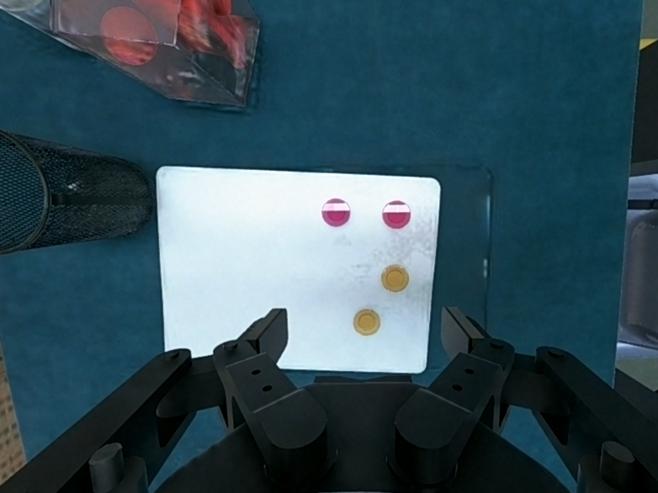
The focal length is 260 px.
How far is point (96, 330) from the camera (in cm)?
29.7
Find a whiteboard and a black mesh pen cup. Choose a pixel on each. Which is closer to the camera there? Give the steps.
Whiteboard: pixel (238, 233), depth ≈ 28.0 cm
Black mesh pen cup: pixel (121, 199), depth ≈ 23.6 cm
Compare the depths: 23.6 < 28.0
Closer to the camera: black mesh pen cup
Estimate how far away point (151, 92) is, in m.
0.266
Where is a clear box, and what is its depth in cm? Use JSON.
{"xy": [176, 12], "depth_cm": 16.5}
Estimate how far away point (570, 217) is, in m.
0.283
